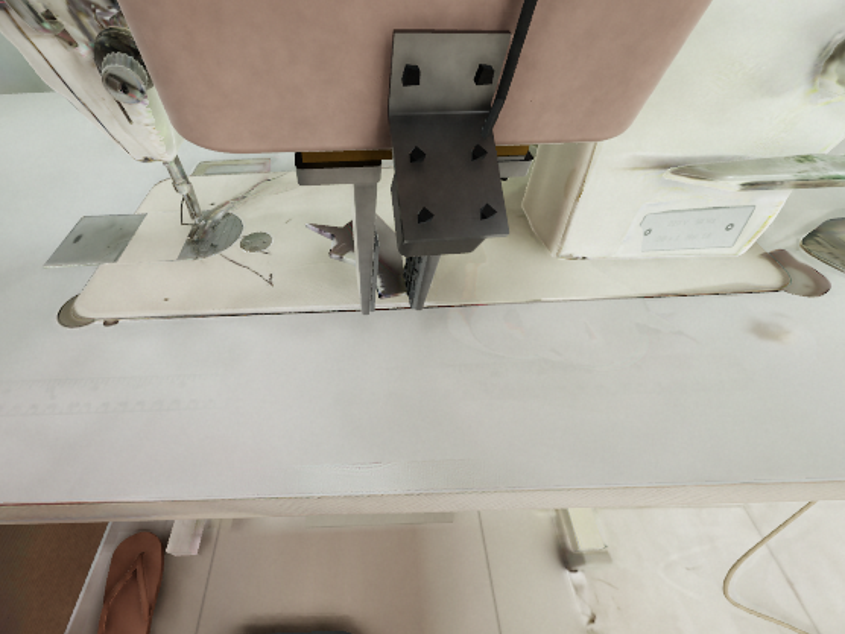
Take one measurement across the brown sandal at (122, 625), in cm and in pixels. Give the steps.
Physical size ≈ 10.3 cm
Edges: (98, 621), (150, 630)
Size in the image = sqrt((150 - 98)^2 + (630 - 621)^2) = 53 px
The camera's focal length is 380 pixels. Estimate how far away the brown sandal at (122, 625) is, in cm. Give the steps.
Distance = focal length * physical size / size in the image = 380 * 10.3 / 53 = 73.8 cm
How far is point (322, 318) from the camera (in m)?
0.24
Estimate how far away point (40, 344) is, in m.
0.24
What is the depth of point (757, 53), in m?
0.17
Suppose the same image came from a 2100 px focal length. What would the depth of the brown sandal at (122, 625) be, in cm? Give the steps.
Distance = focal length * physical size / size in the image = 2100 * 10.3 / 53 = 408.1 cm
